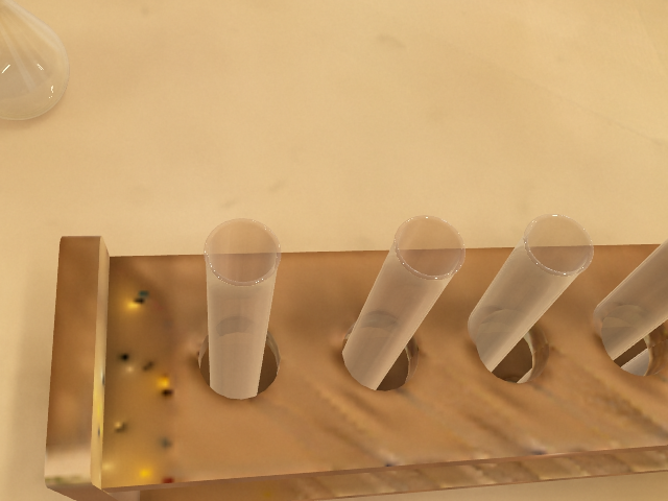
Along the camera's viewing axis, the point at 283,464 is 180 millimetres out.
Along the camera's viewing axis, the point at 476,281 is 209 millimetres out.
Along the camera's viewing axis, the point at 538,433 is 193 millimetres out.
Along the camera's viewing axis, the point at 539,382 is 199 millimetres out.
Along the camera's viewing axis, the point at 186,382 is 185 millimetres out.
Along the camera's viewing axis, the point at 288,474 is 180 millimetres out.
